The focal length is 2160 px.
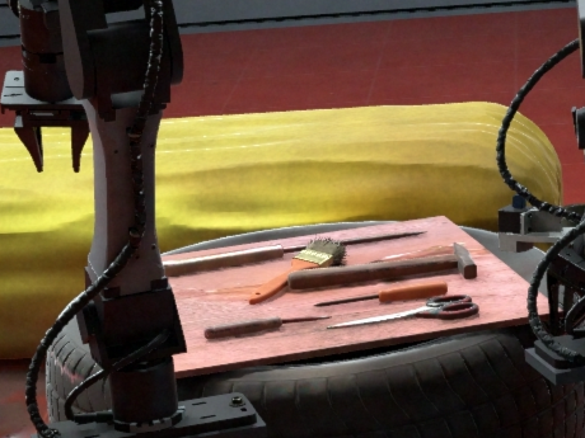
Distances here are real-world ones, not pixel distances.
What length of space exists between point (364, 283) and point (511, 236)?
0.233 m

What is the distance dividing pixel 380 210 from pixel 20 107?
77.7 cm

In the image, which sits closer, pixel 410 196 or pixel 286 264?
pixel 286 264

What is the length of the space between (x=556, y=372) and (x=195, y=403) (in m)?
0.350

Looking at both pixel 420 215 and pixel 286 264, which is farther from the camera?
pixel 420 215

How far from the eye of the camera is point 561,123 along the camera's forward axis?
13.196 feet

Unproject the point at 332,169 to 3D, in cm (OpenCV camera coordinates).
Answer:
(5.3, -6.6, 286.1)

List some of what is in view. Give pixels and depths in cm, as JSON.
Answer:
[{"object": "orange handled paint brush", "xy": [333, 254], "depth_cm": 250.9}, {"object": "orange screwdriver", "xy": [387, 293], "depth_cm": 236.0}, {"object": "scissors", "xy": [452, 304], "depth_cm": 230.8}]

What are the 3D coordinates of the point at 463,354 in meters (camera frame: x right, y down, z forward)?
(0.177, 0.141, 2.223)

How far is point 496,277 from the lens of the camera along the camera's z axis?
2418 mm

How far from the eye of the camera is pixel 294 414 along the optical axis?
7.143ft

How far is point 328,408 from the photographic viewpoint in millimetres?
2175

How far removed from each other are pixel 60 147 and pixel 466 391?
992 mm

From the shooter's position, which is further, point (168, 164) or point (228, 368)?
point (168, 164)

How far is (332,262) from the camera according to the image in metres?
2.508

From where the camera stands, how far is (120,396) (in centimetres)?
199.3

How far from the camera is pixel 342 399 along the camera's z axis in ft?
7.139

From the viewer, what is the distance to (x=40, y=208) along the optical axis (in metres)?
2.901
